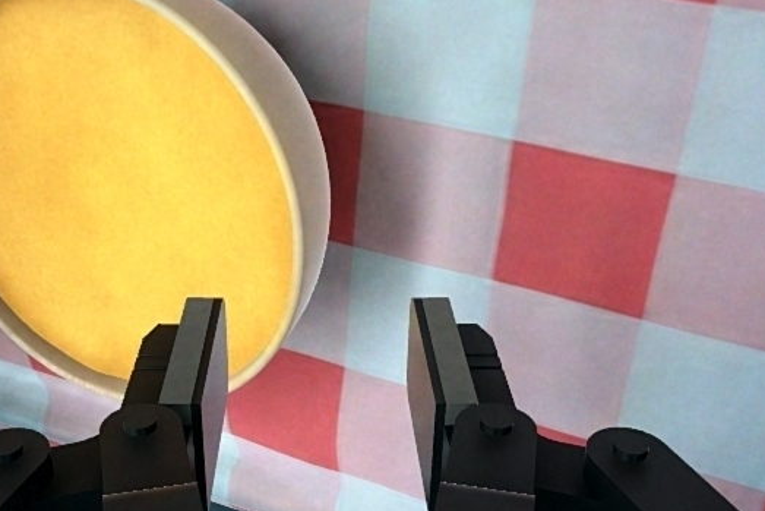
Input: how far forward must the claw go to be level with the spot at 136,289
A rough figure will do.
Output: 3 inches
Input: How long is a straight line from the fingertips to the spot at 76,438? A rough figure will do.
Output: 8 inches
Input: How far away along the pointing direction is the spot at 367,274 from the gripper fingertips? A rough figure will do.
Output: 4 inches
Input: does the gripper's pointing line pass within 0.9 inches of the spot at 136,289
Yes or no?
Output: no
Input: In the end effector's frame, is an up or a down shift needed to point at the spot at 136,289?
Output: down
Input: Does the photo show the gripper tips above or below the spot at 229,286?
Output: below
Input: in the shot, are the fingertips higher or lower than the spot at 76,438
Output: higher
